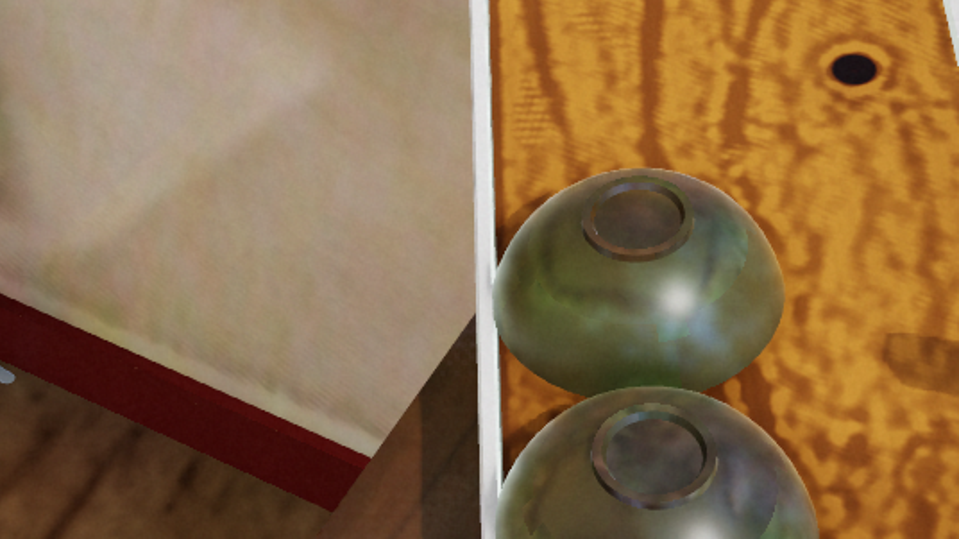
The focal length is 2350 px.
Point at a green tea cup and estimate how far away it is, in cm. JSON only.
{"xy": [693, 305], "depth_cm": 62.8}
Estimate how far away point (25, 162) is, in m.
1.650
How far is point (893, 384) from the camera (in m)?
0.630
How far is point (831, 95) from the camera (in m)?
0.707
